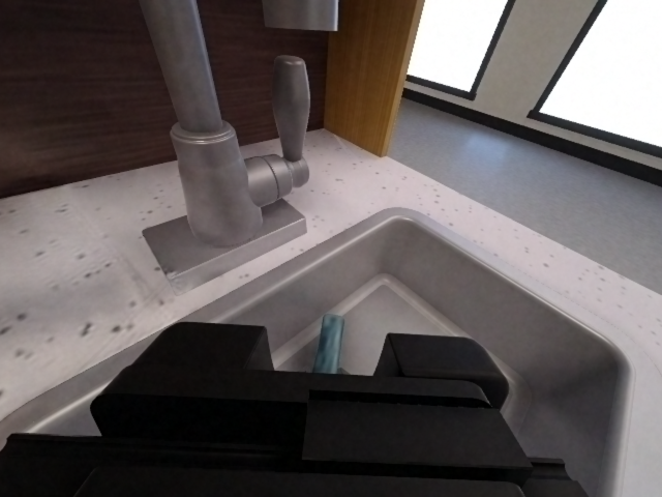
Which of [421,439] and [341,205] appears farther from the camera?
[341,205]

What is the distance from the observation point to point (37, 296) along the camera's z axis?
0.13 meters

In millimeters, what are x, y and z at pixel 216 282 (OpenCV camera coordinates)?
(-67, 20, 148)

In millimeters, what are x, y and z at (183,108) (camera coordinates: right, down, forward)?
(-62, -60, 107)

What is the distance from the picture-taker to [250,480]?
0.03 metres

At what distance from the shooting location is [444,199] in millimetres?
235

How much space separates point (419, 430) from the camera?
0.110 feet

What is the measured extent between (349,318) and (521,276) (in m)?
0.13

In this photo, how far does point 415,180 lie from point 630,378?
204mm

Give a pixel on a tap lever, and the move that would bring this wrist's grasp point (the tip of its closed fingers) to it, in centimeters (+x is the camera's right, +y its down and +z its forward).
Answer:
[290, 112], offset (-1.8, -15.2, -1.2)

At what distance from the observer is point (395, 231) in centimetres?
21.1

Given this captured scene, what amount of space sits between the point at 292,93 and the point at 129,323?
14.5 centimetres

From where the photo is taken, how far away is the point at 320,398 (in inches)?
1.47

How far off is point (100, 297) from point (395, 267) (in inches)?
8.23

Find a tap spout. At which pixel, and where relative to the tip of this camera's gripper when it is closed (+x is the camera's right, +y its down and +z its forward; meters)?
(176, 39), offset (-0.052, -0.152, -0.058)

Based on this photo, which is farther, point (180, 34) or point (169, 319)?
point (169, 319)

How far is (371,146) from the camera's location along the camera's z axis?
0.952ft

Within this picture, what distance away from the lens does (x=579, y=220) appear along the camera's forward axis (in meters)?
1.35

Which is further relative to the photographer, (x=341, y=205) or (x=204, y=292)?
(x=341, y=205)
